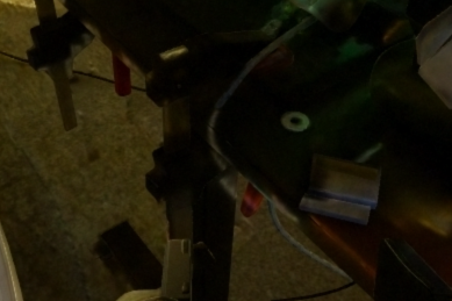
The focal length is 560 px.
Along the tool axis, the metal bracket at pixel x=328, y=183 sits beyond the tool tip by 15.6 centimetres.
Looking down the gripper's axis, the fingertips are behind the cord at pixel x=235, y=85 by 22.2 centimetres.
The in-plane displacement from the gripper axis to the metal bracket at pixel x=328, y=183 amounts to 5.6 centimetres right and 2.3 centimetres down.
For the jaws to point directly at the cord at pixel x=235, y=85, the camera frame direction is up.
